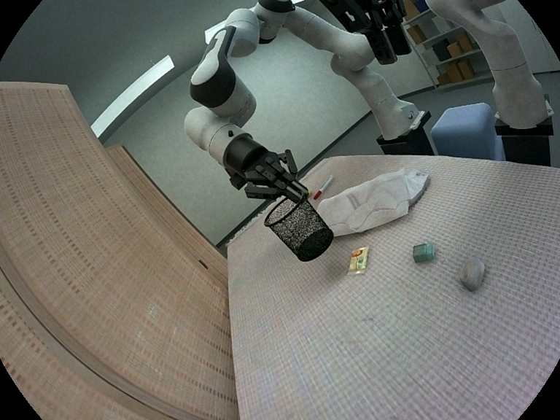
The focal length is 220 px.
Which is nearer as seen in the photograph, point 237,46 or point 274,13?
point 237,46

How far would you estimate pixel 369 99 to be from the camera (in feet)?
2.194

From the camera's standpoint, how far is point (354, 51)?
53.1 centimetres

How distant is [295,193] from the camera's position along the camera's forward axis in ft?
1.263

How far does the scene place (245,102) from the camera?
42.9 centimetres

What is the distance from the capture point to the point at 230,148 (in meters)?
0.407

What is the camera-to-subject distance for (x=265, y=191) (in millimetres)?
387

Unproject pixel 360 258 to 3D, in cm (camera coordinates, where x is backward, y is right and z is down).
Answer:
(-40.0, 15.7, 9.5)

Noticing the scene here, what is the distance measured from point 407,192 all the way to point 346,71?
20.58 inches

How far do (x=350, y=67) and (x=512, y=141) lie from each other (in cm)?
56.5

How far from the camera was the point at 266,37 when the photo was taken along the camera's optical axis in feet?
1.879

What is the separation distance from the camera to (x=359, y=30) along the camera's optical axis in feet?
0.484

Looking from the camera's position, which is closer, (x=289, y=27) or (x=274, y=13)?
(x=274, y=13)

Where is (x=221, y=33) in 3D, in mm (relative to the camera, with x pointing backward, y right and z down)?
(-386, -139, -420)

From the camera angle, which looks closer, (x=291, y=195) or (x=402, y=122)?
(x=291, y=195)

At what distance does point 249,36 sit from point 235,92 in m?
0.222

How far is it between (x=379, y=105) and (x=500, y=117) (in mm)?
424

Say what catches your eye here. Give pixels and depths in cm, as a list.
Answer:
- yellow candy packet [362, 253]: 40.6 cm
- grey stone [472, 275]: 19.2 cm
- black mesh pen holder [317, 249]: 38.1 cm
- white bag [361, 218]: 45.8 cm
